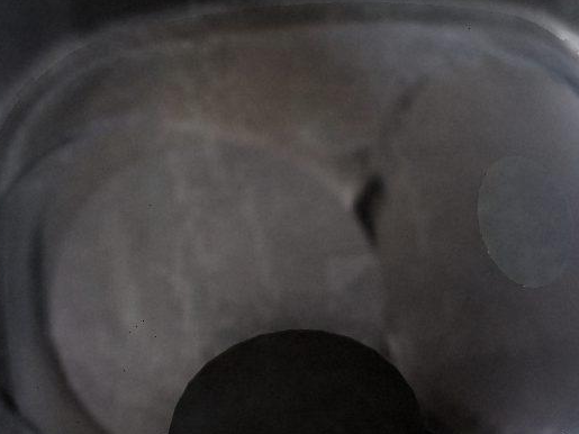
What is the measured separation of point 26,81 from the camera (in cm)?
17.2

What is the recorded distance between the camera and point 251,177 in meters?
0.174

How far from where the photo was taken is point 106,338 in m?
0.150

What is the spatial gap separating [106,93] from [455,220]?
212 millimetres

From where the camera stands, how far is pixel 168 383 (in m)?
0.146

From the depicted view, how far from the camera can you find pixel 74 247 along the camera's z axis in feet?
0.524

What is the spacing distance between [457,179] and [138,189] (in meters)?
0.170

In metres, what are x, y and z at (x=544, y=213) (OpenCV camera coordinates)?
(0.156, -0.002, 0.177)

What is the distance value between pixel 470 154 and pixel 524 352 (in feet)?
0.383

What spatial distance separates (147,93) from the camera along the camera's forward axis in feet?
0.603

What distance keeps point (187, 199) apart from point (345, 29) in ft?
0.473

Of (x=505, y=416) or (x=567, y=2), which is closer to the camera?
(x=505, y=416)

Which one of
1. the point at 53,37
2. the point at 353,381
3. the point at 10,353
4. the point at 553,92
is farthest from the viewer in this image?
the point at 553,92

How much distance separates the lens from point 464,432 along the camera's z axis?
0.477 ft

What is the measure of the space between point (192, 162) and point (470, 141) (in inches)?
6.18

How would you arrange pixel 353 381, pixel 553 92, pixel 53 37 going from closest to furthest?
pixel 353 381, pixel 53 37, pixel 553 92

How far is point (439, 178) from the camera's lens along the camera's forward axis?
179mm

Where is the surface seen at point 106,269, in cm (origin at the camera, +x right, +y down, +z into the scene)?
(-9.1, 2.6, 15.8)

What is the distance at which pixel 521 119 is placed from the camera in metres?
0.193

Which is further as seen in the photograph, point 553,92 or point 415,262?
point 553,92

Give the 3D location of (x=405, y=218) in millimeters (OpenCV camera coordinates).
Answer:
(58, 1, 172)

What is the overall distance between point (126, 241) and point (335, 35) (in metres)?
0.171

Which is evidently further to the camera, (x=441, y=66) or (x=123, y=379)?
(x=441, y=66)
